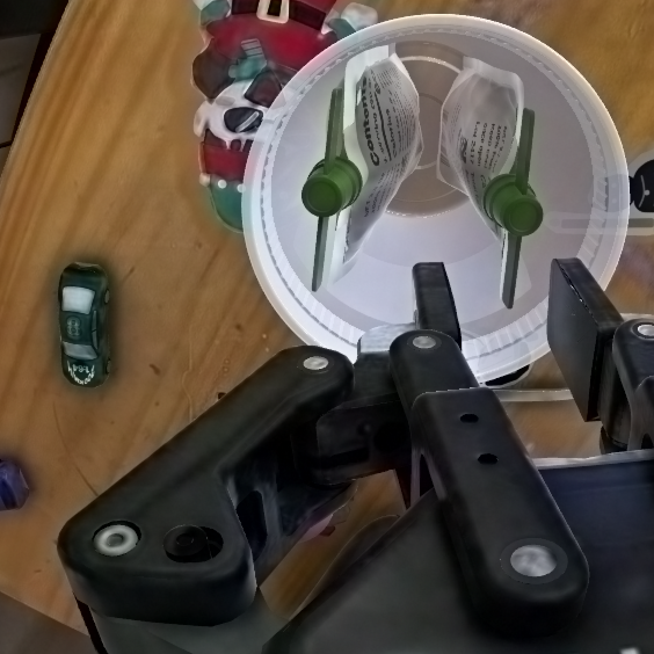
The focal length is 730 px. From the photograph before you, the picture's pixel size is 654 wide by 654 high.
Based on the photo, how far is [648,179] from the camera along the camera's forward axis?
336mm

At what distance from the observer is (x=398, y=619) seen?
0.073 metres

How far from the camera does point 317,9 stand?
0.312 m

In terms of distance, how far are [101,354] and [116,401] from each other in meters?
0.040

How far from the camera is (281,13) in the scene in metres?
0.314

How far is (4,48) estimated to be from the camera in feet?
4.020

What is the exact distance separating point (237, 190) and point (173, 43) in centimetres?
7.9

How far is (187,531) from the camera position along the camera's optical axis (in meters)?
0.082

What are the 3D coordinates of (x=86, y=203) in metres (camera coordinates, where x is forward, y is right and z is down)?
(0.362, -0.125, -0.061)

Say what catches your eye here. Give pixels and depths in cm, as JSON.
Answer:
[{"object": "drink pouch", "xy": [391, 129], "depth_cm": 26.0}]

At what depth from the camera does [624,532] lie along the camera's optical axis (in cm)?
8.1

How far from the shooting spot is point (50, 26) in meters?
0.997

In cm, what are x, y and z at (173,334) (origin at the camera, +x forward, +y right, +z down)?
(39.1, -8.3, 0.5)
